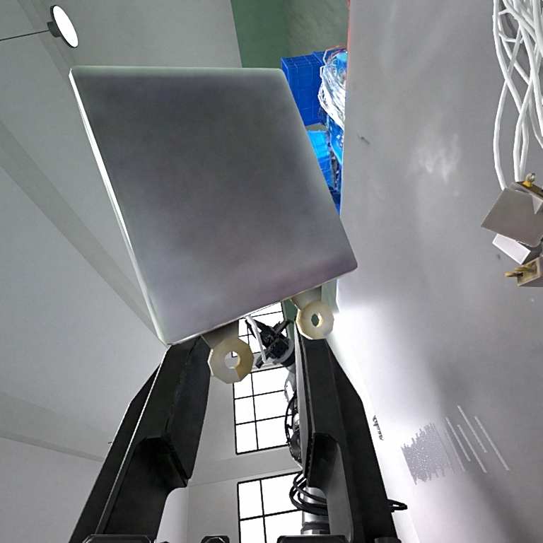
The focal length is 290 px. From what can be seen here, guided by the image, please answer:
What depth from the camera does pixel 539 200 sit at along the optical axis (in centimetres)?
16.2

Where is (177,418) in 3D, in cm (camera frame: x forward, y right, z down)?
(7.3, -2.4, 3.7)

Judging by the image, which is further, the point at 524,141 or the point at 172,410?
the point at 524,141

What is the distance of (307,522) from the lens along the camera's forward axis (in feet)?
1.420

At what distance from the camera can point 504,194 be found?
175 millimetres

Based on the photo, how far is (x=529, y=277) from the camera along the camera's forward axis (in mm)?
146

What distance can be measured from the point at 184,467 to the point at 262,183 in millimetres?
79

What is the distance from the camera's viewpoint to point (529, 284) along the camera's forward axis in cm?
15.3

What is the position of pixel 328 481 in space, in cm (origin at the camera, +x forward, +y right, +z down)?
(7.3, 1.5, 5.4)

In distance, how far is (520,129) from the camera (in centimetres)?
20.5

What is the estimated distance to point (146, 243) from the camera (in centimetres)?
2.8

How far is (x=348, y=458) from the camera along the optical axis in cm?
6.0

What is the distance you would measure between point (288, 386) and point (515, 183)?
57.3cm

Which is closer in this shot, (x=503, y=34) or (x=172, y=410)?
(x=172, y=410)

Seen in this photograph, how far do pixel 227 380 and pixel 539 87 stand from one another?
294 mm

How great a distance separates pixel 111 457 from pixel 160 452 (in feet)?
0.037

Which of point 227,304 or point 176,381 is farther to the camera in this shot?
point 176,381
